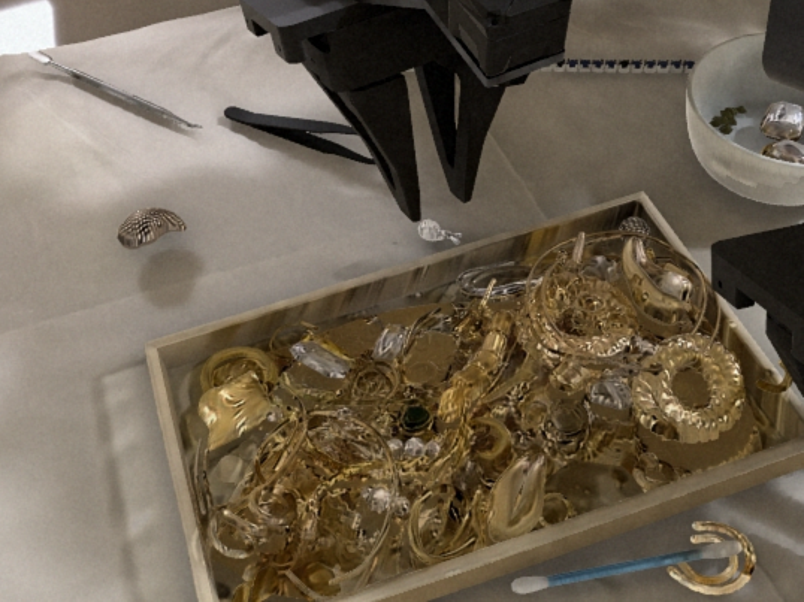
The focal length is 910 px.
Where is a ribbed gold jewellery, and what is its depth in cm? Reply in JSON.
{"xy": [715, 360], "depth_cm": 33.2}
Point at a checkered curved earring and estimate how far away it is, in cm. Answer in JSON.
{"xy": [144, 220], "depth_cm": 40.0}
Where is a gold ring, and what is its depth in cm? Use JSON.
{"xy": [750, 562], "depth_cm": 29.3}
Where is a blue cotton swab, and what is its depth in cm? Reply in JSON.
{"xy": [736, 547], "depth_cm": 29.5}
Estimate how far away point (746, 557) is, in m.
0.295
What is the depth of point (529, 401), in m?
0.336
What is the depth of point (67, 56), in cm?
53.2
